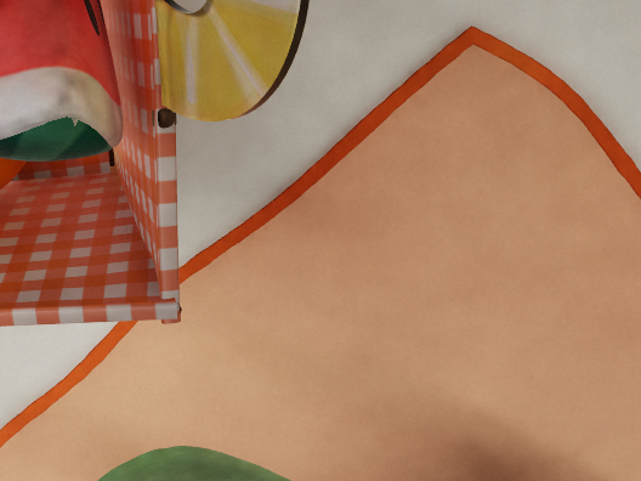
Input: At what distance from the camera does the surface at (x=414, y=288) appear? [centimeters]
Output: 34.4
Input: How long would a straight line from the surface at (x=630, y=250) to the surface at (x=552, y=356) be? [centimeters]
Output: 4.3
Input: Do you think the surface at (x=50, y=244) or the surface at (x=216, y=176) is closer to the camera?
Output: surface at (x=50, y=244)
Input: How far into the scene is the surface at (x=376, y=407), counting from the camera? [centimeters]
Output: 35.3
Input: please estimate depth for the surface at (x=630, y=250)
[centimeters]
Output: 34.7
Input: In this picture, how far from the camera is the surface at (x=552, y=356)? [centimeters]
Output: 35.4
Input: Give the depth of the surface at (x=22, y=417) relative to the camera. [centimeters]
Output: 34.0
